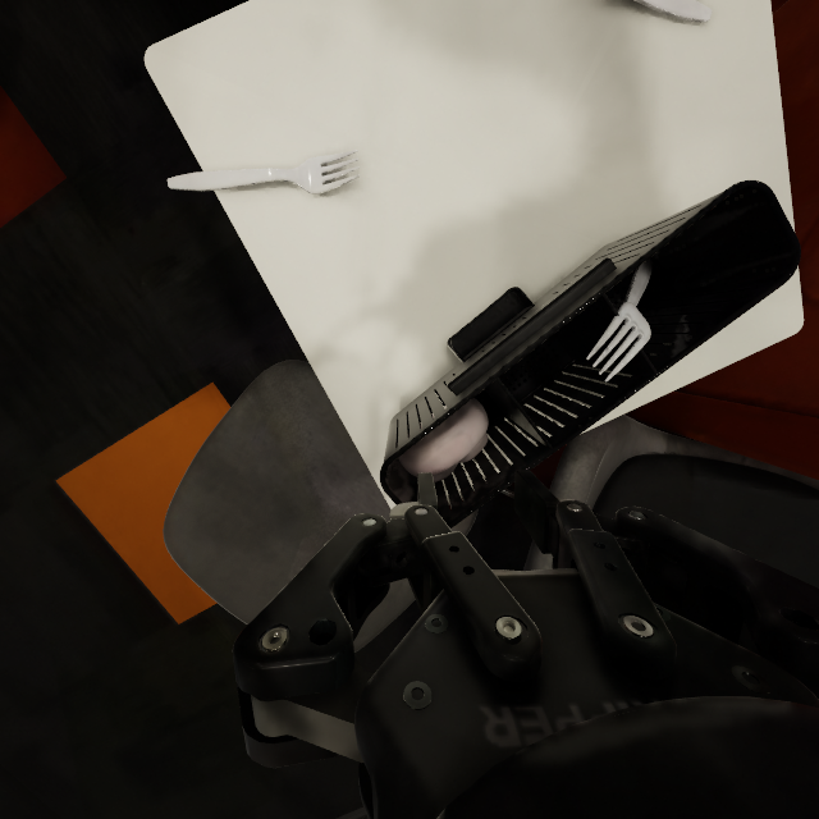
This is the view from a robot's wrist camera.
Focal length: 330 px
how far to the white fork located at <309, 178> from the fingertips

27.1 cm

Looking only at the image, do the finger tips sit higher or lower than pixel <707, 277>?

lower

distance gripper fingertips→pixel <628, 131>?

31.2 cm

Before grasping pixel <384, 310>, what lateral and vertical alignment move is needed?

5.1 cm to the left and 9.9 cm up

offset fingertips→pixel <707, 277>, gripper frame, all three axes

17.4 cm to the right, 11.6 cm up and 8.3 cm forward

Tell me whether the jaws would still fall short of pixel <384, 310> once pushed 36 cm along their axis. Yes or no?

no

